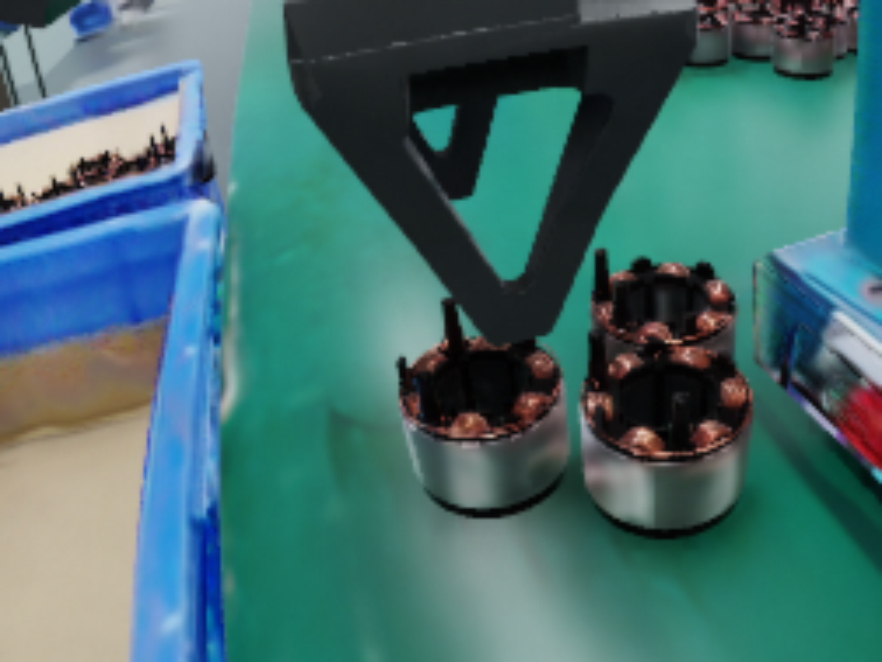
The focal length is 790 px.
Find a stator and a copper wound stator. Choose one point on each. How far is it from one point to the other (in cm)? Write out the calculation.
Stator: pixel (516, 453), depth ≈ 21.4 cm
Copper wound stator: pixel (663, 443), depth ≈ 20.4 cm
Offset in the image plane ≈ 3.9 cm
Depth offset = 21.4 - 20.4 = 1.0 cm
Total distance = sqrt(offset in the image plane^2 + depth offset^2) = sqrt(3.9^2 + 1.0^2) = 4.0 cm
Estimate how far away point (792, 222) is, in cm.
37.3
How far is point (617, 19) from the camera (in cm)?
12.1
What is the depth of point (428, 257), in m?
0.150
